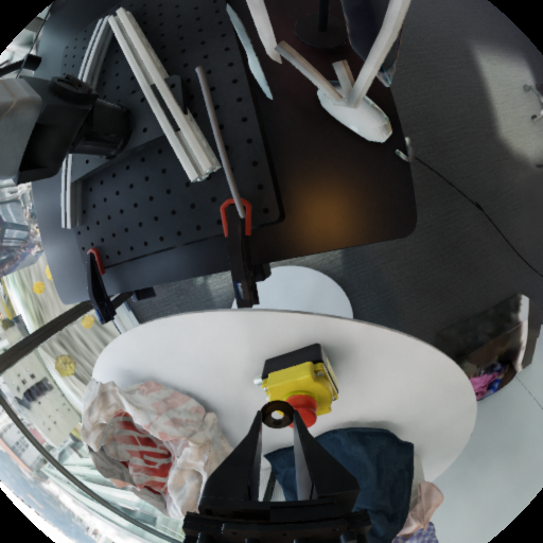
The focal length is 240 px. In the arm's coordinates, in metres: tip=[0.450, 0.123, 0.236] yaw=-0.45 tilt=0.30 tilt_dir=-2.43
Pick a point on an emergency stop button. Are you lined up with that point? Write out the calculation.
Emergency stop button: pixel (295, 377)
Going straight down, the gripper lands at: (290, 321)
Offset right in the image ≈ 0.009 m
Offset up in the image ≈ -0.038 m
Image right, in the arm's axes = (cos(yaw), sin(yaw)) = (cos(-0.45), sin(-0.45)) = (0.900, -0.435)
Image up, in the arm's axes = (-sin(yaw), cos(yaw)) = (0.435, 0.900)
Move = offset right × image right + offset up × image up = 0.009 × (0.900, -0.435) + (-0.038) × (0.435, 0.900) = (-0.008, -0.038) m
New position = tip + move = (0.450, 0.123) + (-0.008, -0.038) = (0.442, 0.085) m
Distance to move = √((-0.008)² + (-0.038)²) = 0.039 m
Lined up (within 0.02 m)? 0.039 ≥ 0.02, so no
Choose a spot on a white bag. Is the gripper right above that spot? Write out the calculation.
White bag: pixel (162, 433)
Going straight down, the gripper lands at: (290, 321)
Offset right in the image ≈ -0.167 m
Offset up in the image ≈ -0.153 m
Image right, in the arm's axes = (cos(yaw), sin(yaw)) = (cos(-0.45), sin(-0.45)) = (0.900, -0.435)
Image up, in the arm's axes = (-sin(yaw), cos(yaw)) = (0.435, 0.900)
Move = offset right × image right + offset up × image up = -0.167 × (0.900, -0.435) + (-0.153) × (0.435, 0.900) = (-0.217, -0.065) m
New position = tip + move = (0.450, 0.123) + (-0.217, -0.065) = (0.233, 0.058) m
Distance to move = √((-0.217)² + (-0.065)²) = 0.227 m
Lined up (within 0.02 m)? 0.227 ≥ 0.02, so no
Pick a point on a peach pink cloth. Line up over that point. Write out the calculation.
Peach pink cloth: pixel (425, 494)
Going straight down, the gripper lands at: (290, 321)
Offset right in the image ≈ 0.266 m
Offset up in the image ≈ -0.300 m
Image right, in the arm's axes = (cos(yaw), sin(yaw)) = (cos(-0.45), sin(-0.45)) = (0.900, -0.435)
Image up, in the arm's axes = (-sin(yaw), cos(yaw)) = (0.435, 0.900)
Move = offset right × image right + offset up × image up = 0.266 × (0.900, -0.435) + (-0.300) × (0.435, 0.900) = (0.109, -0.386) m
New position = tip + move = (0.450, 0.123) + (0.109, -0.386) = (0.559, -0.263) m
Distance to move = √(0.109² + (-0.386)²) = 0.401 m
Lined up already (within 0.02 m)? 0.401 ≥ 0.02, so no
